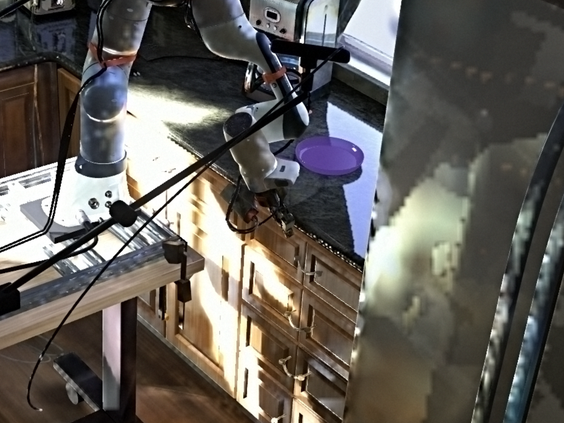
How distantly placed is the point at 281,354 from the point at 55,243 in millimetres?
713

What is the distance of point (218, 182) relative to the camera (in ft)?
9.748

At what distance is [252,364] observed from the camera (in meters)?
3.141

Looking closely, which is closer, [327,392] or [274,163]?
[274,163]

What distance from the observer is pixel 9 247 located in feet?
8.531

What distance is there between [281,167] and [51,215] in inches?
23.83

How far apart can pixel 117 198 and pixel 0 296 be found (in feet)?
1.504

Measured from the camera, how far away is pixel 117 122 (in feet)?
8.645

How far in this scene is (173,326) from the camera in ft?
11.238

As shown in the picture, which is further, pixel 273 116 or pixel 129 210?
pixel 273 116

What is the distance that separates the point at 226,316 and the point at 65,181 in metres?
0.695

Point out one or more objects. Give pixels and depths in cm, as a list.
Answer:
- purple plate (333,153): 300.0 cm

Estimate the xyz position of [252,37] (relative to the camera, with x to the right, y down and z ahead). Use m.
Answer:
(-0.066, -0.391, 2.480)

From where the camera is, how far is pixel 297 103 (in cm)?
241.9

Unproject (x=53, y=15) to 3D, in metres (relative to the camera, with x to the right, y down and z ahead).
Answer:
(-0.754, -0.647, 3.633)

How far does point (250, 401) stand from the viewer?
10.589 ft

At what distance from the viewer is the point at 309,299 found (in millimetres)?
2821
